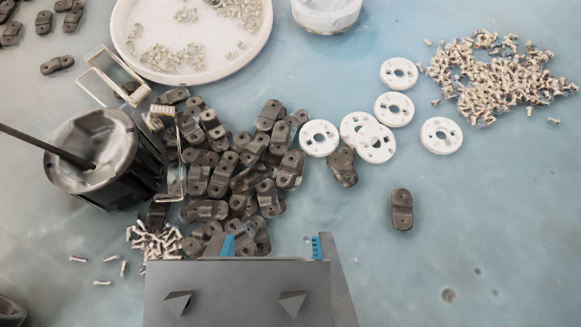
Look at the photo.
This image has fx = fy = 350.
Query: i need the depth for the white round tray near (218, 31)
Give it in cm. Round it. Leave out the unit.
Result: 26
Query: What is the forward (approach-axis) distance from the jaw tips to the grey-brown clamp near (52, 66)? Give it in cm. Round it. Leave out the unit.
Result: 12
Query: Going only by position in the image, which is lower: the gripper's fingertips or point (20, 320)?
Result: point (20, 320)
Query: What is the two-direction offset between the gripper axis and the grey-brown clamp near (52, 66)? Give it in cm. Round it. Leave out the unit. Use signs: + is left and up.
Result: +16, +8
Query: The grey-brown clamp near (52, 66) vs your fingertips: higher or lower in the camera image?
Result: higher
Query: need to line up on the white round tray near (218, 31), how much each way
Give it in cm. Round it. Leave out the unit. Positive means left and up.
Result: +5, +10
